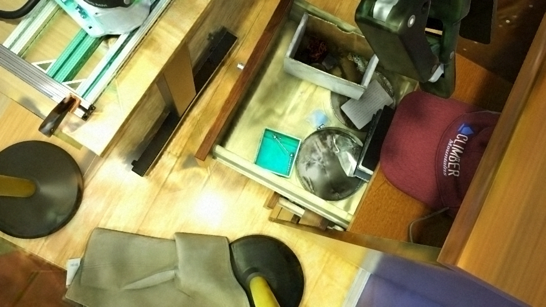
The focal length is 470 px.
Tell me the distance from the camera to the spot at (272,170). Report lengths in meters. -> approx. 0.82 m
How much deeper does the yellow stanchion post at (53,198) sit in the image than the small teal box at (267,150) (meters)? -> approx. 0.85 m
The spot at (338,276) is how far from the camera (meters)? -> approx. 1.79 m
